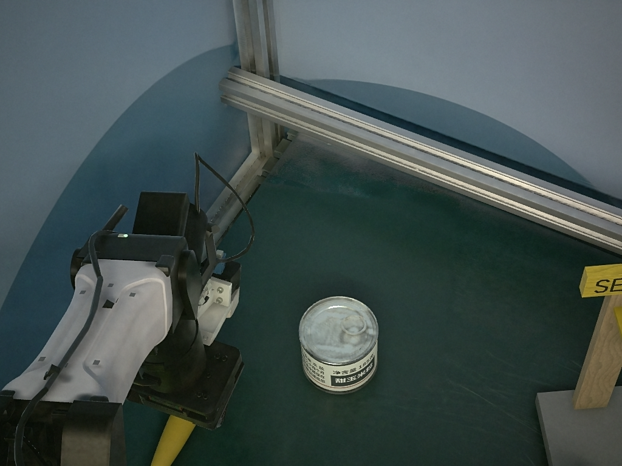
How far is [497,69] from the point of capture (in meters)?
1.030

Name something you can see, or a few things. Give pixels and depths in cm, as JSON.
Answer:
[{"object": "round food tin", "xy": [328, 358], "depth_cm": 100.0}]

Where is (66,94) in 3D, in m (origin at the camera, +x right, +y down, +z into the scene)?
(-0.202, -0.115, 0.905)

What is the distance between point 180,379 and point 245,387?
151 millimetres

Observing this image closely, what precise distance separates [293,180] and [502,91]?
0.860ft

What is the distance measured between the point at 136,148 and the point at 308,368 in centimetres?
26.6

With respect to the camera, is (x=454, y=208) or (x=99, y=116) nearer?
(x=99, y=116)

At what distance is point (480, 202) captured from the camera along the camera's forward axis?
3.827 feet

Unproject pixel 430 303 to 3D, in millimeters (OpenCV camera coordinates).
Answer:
(119, 71, 1094)

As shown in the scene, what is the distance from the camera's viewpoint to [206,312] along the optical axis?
97.1 centimetres

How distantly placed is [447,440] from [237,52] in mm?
466

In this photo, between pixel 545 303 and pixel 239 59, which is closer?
pixel 545 303

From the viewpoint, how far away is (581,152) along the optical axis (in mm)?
1052

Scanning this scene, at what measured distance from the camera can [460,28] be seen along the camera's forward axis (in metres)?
1.017

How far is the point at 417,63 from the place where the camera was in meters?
1.079

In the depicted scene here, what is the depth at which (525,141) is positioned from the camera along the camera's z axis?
1082 millimetres

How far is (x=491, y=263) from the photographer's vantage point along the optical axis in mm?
1120

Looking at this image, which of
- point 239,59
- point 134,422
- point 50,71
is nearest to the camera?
point 50,71
